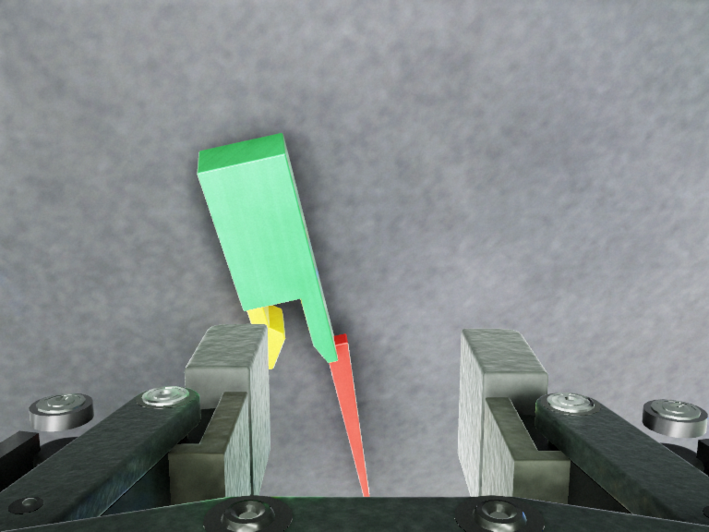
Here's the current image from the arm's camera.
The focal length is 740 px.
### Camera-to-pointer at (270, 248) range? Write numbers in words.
Five inches

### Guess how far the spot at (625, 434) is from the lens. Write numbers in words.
Three inches

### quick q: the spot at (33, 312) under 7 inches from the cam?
Yes

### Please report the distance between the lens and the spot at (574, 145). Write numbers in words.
Five inches

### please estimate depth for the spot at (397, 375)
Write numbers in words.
Six inches

